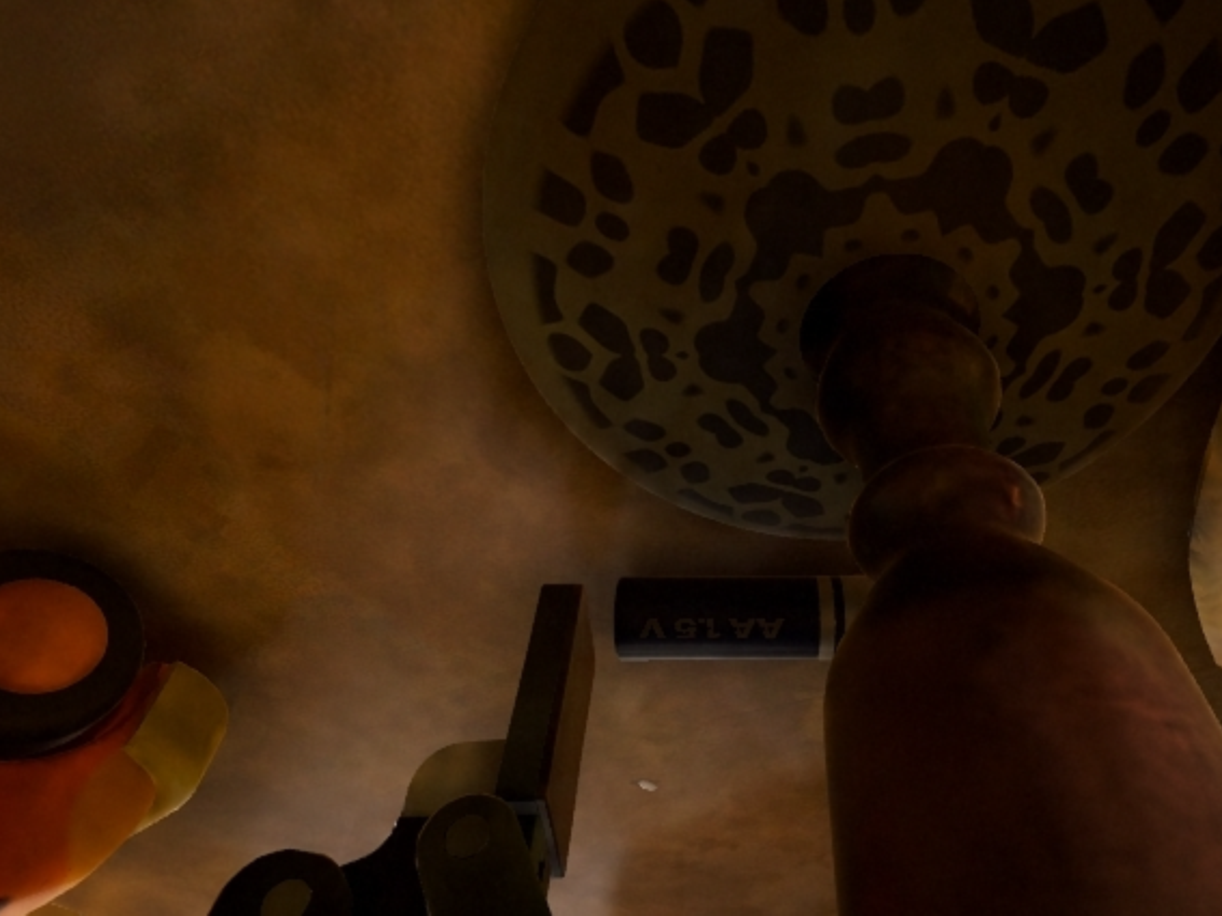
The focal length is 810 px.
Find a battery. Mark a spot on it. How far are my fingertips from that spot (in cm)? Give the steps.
Where the fingertips would meet: pixel (782, 597), depth: about 14.2 cm
Battery: pixel (753, 630), depth: about 13.2 cm
Forward = object depth - fingertip depth = 13.2 - 14.2 = -1.0 cm
Right of the fingertips: about -0.6 cm
Down from the fingertips: about 0.4 cm
Straight-line distance = sqrt(forward^2 + right^2 + down^2) = sqrt((-1.0)^2 + (-0.6)^2 + 0.4^2) = 1.2 cm
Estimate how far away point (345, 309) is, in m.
0.11
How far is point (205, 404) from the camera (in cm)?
12.0
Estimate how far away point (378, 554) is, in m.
0.14
